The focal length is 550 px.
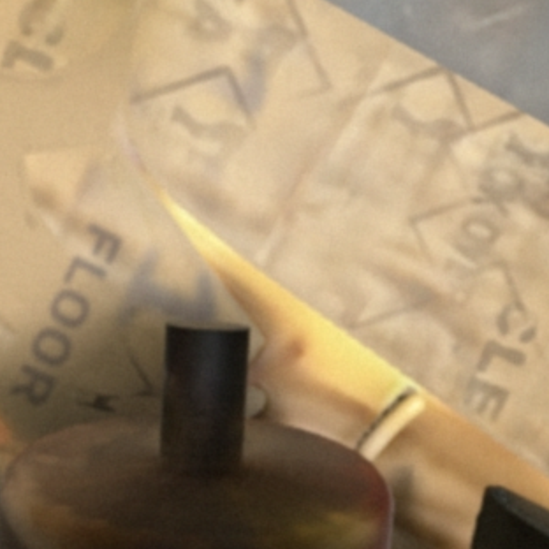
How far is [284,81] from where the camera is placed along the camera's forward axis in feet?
0.413

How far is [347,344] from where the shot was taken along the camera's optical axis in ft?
0.415

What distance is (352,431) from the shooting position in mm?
126

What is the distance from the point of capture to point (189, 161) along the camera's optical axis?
0.123 metres

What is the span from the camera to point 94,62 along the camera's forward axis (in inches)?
4.77

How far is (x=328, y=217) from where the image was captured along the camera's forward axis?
0.126 meters

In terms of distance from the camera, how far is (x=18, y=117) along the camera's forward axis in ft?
0.391

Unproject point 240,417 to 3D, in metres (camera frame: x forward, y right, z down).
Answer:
(0.088, -0.006, 0.024)

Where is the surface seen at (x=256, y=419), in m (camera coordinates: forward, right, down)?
(0.119, -0.005, 0.032)

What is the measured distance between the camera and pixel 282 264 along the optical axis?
4.92 inches

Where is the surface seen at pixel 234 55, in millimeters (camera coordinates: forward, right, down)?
(125, -10, -47)

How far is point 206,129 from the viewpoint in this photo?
0.124 metres
